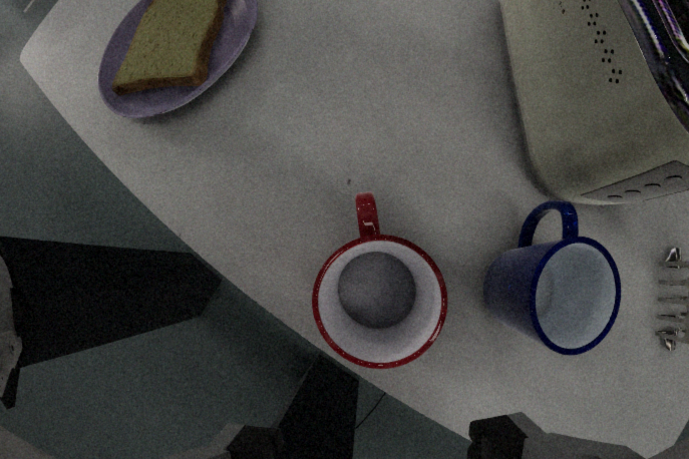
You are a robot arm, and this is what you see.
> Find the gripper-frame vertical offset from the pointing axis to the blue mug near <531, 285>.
Up: 3.8 cm.
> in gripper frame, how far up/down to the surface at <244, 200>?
Up: 10.6 cm.
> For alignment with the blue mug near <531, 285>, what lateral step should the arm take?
Right: 9.2 cm.
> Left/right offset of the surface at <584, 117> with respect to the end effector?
Right: 13.3 cm.
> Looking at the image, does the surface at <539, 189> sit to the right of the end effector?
Yes.
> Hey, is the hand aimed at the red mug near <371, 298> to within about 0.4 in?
No.
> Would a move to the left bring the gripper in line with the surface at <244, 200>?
Yes.
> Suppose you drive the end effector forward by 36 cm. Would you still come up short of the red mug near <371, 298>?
No.
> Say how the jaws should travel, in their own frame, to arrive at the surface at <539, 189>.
Right: 15.5 cm, then up: 11.8 cm, then forward: 18.8 cm.
